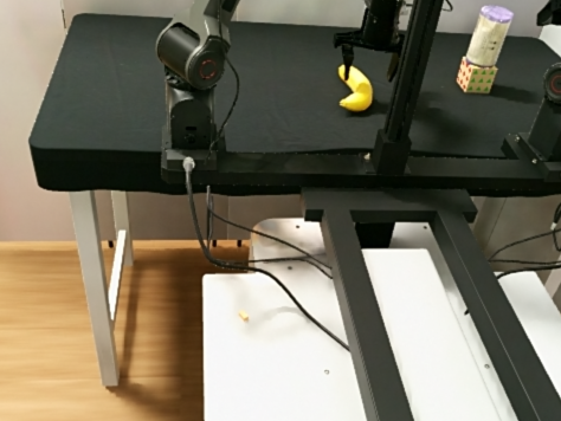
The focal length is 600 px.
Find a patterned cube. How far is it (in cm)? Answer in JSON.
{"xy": [472, 76], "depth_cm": 126.9}
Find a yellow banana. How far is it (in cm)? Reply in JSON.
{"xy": [362, 101], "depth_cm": 115.1}
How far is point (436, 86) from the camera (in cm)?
129.9
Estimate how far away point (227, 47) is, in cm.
83.2
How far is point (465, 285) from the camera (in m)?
0.826
